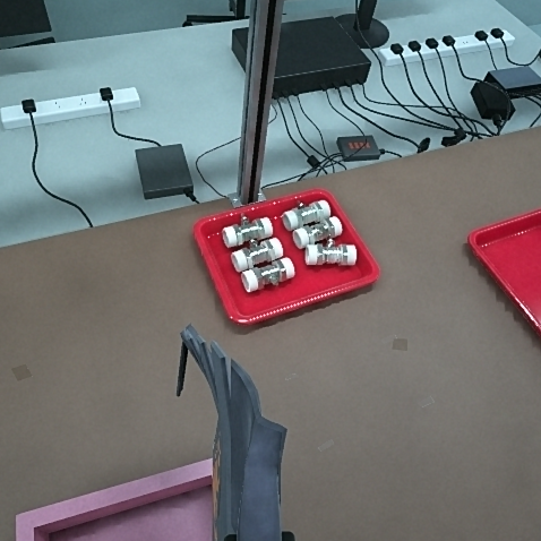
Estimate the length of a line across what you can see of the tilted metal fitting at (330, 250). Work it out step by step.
Actual size: about 8.5 cm
Edge pixels: (305, 250), (347, 250)
Size in the image = 347 - 305 = 42 px
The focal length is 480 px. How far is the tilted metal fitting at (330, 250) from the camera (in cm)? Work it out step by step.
Depth = focal length * actual size / size in the image = 480 * 8.5 / 42 = 97.1 cm
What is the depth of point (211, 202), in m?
1.096
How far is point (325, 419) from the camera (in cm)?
83.0
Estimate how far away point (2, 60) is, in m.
1.353
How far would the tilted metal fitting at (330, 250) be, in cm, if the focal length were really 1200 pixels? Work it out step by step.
Depth = focal length * actual size / size in the image = 1200 * 8.5 / 42 = 242.9 cm
